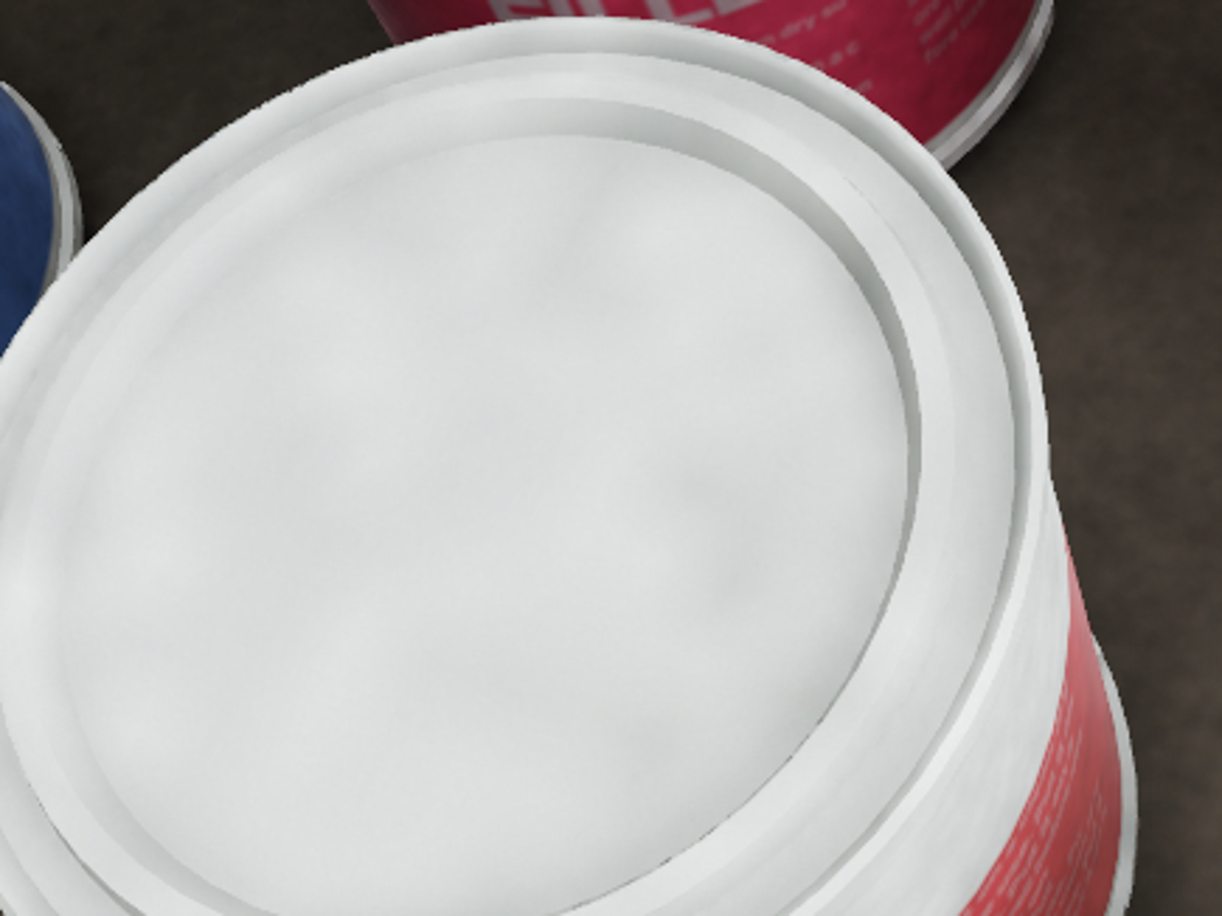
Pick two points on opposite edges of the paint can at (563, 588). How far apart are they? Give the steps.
Actual size ≈ 13.8 cm
Endpoints: (14, 335), (1134, 852)
Apparent size = √((1134 - 14)² + (852 - 335)²) = 1234 px
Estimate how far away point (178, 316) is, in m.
0.220
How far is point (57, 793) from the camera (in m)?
0.191
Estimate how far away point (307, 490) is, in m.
0.207
